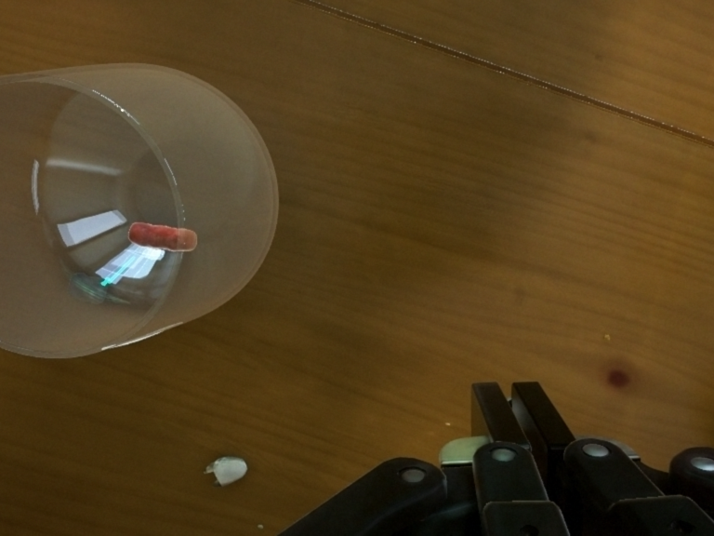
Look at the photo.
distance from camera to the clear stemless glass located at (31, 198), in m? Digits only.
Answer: 0.222
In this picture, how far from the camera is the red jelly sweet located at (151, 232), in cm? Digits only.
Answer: 24.0
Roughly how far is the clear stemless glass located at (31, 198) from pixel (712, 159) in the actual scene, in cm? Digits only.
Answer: 26.6
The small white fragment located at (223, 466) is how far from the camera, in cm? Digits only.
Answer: 27.5
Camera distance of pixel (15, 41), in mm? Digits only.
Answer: 248
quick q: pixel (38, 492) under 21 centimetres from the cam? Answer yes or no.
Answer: no
